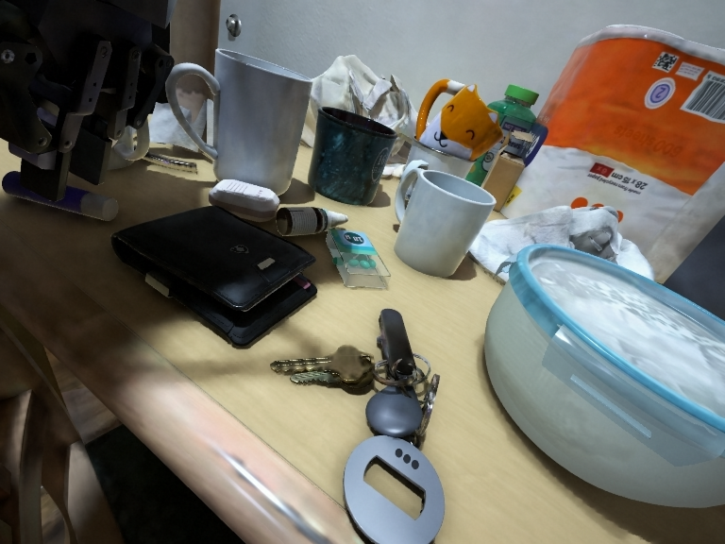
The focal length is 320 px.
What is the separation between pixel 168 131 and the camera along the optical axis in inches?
14.10

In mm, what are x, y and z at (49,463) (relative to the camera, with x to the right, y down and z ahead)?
(-383, 234, 392)

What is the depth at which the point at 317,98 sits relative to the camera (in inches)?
20.91

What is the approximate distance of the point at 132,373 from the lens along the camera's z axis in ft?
0.51

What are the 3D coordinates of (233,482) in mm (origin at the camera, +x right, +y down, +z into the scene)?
(-54, 87, 134)

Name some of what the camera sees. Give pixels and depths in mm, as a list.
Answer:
- orange mug (448, 135): 408 mm
- large white mug (269, 129): 300 mm
- black wallet (219, 273): 190 mm
- small white mug (453, 217): 283 mm

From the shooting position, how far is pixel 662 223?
1.598 feet

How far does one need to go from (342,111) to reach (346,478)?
16.54 inches

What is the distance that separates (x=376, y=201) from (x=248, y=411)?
1.135 ft

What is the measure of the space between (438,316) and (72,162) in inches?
11.66

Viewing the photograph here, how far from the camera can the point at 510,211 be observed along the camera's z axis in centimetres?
56.7

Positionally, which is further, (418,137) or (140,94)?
(418,137)

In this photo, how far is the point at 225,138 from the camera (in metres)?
0.31

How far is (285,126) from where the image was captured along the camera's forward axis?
30.7 centimetres

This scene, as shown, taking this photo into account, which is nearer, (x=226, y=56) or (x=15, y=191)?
(x=15, y=191)

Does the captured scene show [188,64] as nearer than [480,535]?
No

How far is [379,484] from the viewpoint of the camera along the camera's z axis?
0.15m

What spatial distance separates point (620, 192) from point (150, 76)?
0.60 m
